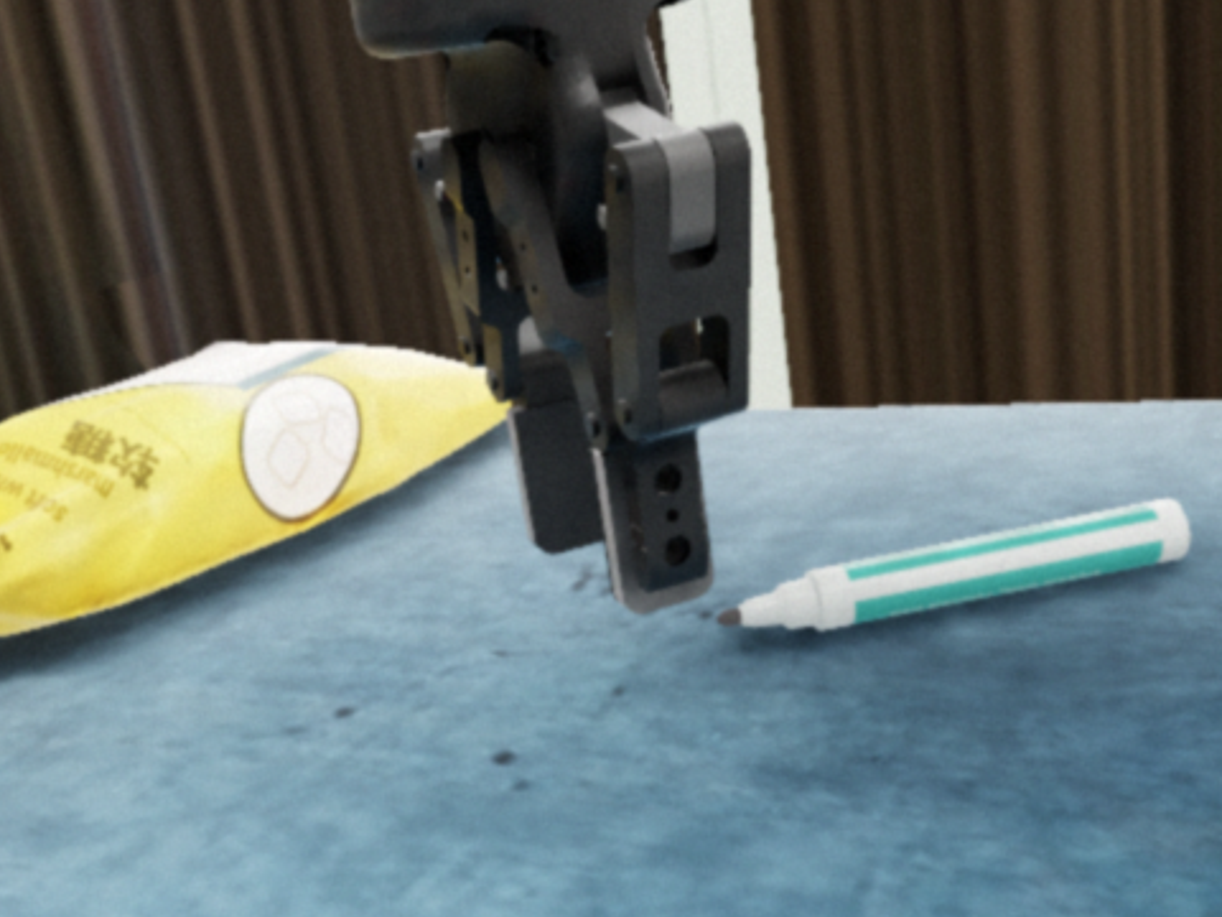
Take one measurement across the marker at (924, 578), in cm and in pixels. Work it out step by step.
True size ≈ 13.1 cm
Edges: (718, 620), (1188, 525)
Size in the image = sqrt((1188 - 718)^2 + (620 - 525)^2) = 480 px
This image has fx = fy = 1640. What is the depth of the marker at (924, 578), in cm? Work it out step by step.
Depth = focal length * true size / size in the image = 1640 * 13.1 / 480 = 44.8 cm
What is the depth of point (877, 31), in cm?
121.2
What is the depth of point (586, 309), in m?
0.338
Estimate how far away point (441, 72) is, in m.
1.071
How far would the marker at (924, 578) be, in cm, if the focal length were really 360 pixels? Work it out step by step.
Depth = focal length * true size / size in the image = 360 * 13.1 / 480 = 9.8 cm
